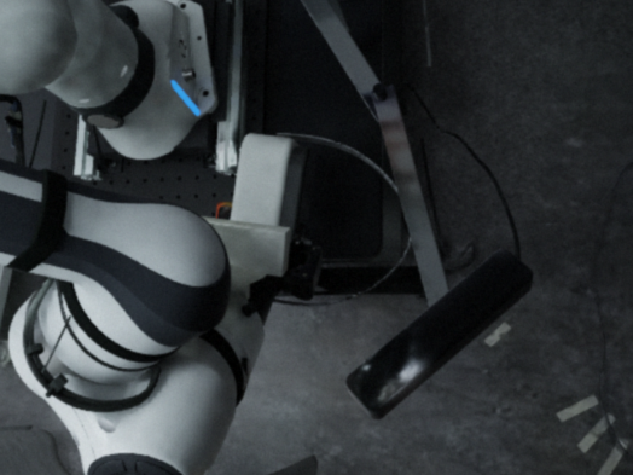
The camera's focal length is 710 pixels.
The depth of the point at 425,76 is 77.9 inches.
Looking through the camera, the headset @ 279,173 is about 29.3 inches away.
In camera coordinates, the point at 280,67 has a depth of 37.2 inches.
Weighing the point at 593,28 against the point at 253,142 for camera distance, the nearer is the point at 253,142.
